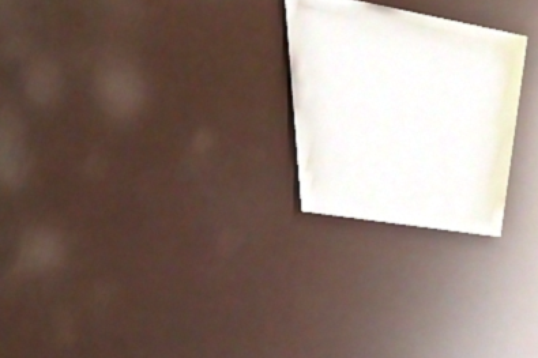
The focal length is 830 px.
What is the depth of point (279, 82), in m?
0.237
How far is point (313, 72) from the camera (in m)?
0.234
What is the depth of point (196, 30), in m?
0.236
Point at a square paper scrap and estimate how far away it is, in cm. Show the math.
Position in the image: (417, 110)
Opposite edges: (293, 98), (514, 128)
Size in pixels = sqrt((514 - 293)^2 + (128 - 98)^2) = 223 px
Actual size ≈ 6.4 cm
Depth = focal length * actual size / size in pixels = 830 * 6.4 / 223 = 23.8 cm
